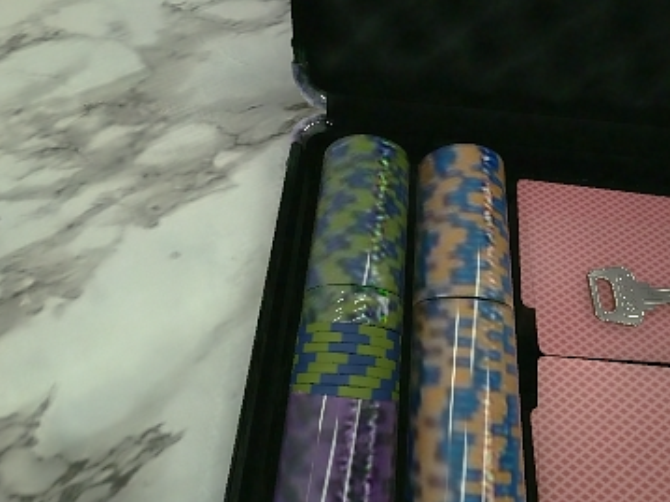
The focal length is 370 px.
<question>How far away does the green blue poker chip at (312, 355) sit from the point where this was shot? In inches, please. Leave out the unit.</question>
<answer>4.9</answer>
<question>How far away does the spot at pixel (562, 234) sit from the point where this was shot? In inches, please. Leave out the unit.</question>
<answer>6.1</answer>
<question>How far away does the spot at pixel (112, 55) sit from the point where this was shot? In inches, please. Leave out the unit.</question>
<answer>9.9</answer>
<question>How far away does the spot at pixel (325, 178) sit from the point where this was shot? In inches, please. Leave out the unit.</question>
<answer>6.3</answer>
<question>How far away does the spot at pixel (122, 370) sit from the point where this was shot? In inches, please. Leave out the unit.</question>
<answer>6.8</answer>
<question>How far away does the spot at pixel (308, 180) sit from the point where this was shot? In inches, please. Leave out the unit.</question>
<answer>7.9</answer>
